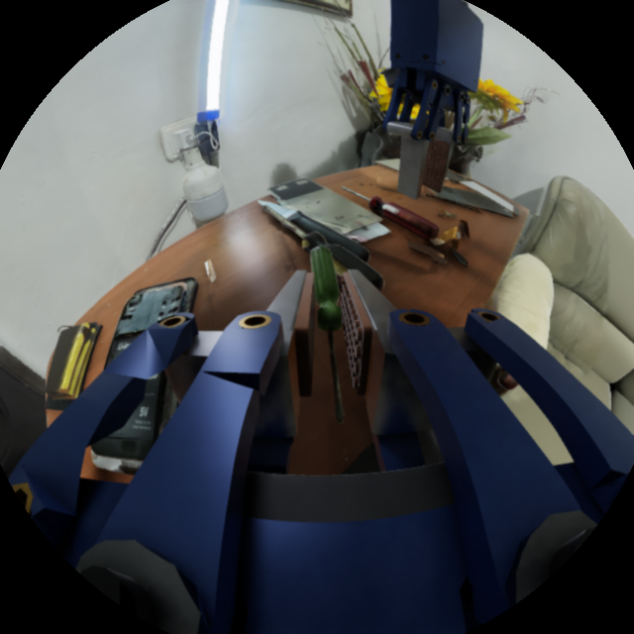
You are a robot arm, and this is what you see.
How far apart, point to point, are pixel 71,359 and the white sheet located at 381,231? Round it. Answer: 12 inches
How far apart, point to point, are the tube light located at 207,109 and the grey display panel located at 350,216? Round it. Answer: 12 inches
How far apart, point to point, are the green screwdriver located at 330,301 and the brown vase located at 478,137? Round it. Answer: 28 inches
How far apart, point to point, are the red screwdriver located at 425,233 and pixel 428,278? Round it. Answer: 2 inches
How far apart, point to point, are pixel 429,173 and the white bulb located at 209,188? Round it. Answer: 13 inches
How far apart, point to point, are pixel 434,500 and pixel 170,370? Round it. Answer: 2 inches
